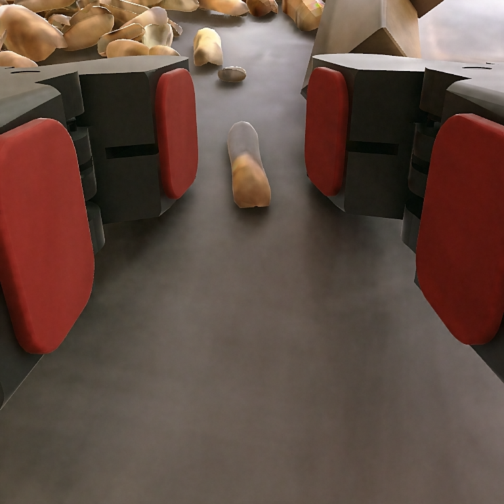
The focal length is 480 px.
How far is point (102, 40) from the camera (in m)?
0.238
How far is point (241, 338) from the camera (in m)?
0.126
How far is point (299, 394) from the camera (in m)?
0.115
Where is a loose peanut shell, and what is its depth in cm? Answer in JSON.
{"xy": [245, 157], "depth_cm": 16.9}
